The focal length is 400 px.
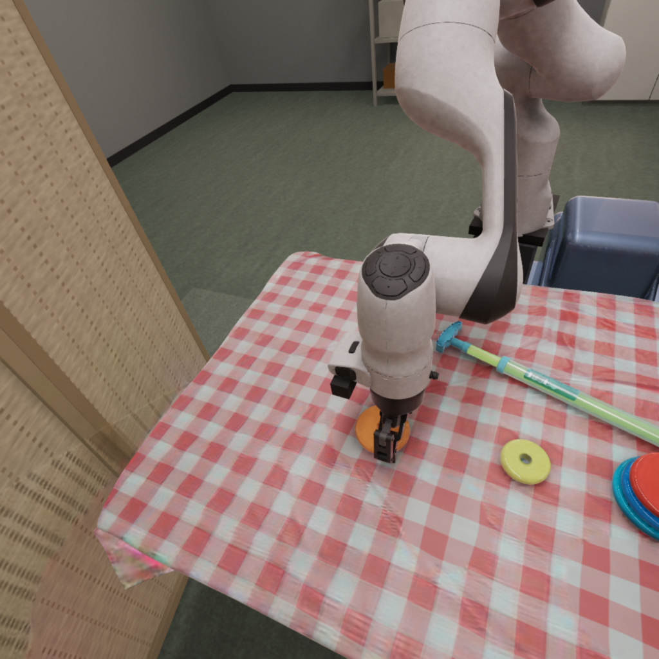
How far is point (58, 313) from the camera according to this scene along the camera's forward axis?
2.486 ft

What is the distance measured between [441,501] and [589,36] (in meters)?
0.770

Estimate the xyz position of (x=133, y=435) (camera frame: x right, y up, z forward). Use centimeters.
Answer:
(-46.1, -24.9, 95.1)

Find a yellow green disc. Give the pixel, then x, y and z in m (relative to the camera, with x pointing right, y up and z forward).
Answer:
(510, 460), at (0.262, -0.189, 0.584)

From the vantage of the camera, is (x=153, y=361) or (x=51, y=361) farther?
(x=153, y=361)

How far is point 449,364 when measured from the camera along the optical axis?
0.737 meters

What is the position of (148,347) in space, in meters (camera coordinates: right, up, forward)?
(-0.475, -0.047, 1.065)

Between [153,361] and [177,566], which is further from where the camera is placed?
[153,361]

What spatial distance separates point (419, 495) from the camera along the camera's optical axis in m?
0.581

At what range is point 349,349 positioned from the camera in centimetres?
53.2

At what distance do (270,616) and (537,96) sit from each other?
968 mm

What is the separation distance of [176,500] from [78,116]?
82.6 centimetres

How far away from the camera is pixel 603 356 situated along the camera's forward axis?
0.706 m

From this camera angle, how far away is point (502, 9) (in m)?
0.501

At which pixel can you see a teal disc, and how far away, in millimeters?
[655, 533], 499 millimeters

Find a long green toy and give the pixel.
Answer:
[651, 432]

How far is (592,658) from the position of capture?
0.438 meters

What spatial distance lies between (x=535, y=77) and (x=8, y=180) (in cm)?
93.7

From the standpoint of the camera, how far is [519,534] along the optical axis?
53.1 cm

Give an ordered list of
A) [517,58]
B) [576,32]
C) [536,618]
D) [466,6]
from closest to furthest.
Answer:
[466,6], [536,618], [576,32], [517,58]
